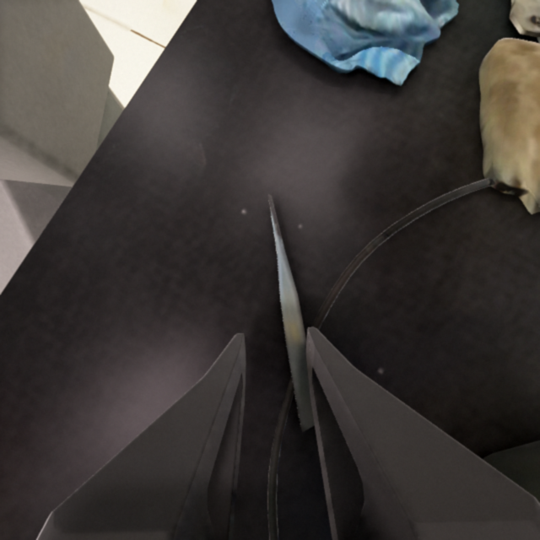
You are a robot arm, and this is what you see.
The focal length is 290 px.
The point at (x=329, y=429) and the tweezers near (x=291, y=299) are 5.1 centimeters apart.
Looking through the camera, the tweezers near (x=291, y=299) are about 12.5 centimeters away.
The photo places the point at (x=227, y=256) at a depth of 13.3 centimeters.
Between the point at (x=29, y=346) and the point at (x=237, y=440), the one more in the foreground is the point at (x=237, y=440).
Out of the point at (x=329, y=429) and the point at (x=509, y=105), closest to the camera is the point at (x=329, y=429).
Looking through the camera, the point at (x=172, y=64) is about 14.6 centimeters away.
